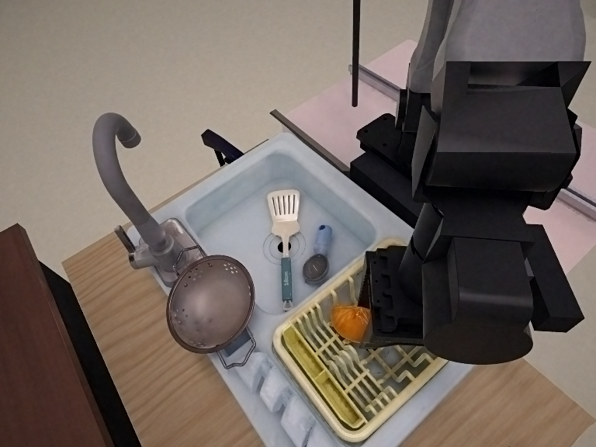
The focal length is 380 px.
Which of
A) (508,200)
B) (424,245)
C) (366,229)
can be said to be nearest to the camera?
(508,200)

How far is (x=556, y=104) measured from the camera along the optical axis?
190mm

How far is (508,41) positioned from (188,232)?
392 millimetres

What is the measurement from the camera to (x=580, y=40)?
0.184 m

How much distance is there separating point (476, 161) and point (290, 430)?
0.267 m

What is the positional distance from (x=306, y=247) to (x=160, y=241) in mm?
201

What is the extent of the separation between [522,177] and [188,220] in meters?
0.415

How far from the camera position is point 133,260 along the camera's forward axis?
422mm

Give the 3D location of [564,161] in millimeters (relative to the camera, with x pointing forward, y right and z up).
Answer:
(193, 134, 31)

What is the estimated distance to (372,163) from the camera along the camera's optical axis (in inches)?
22.55

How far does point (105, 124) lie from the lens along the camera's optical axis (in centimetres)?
33.1

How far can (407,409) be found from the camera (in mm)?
348

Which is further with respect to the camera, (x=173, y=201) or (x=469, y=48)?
(x=173, y=201)

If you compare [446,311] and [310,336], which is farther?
[310,336]

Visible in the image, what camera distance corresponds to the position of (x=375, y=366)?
424 millimetres

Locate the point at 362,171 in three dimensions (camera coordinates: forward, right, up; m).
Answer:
(0.566, 0.094, 0.077)

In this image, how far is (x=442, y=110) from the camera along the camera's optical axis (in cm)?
20.2
